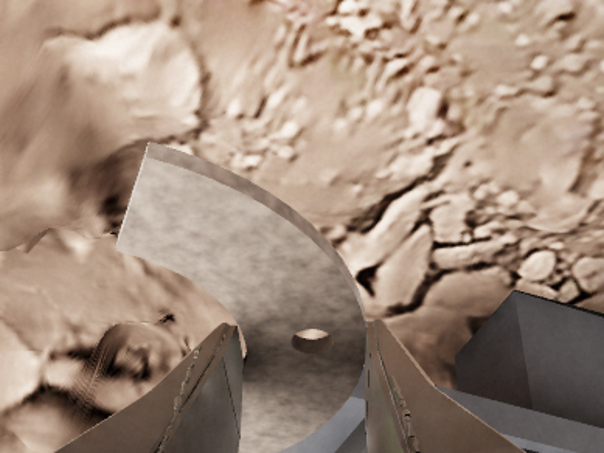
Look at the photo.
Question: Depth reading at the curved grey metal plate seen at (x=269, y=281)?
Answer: 133 millimeters

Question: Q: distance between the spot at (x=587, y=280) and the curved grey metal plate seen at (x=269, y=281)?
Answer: 270 millimeters

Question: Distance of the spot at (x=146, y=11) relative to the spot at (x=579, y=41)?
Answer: 144 millimeters

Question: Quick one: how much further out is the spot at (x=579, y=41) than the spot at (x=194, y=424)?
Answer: 178 millimeters

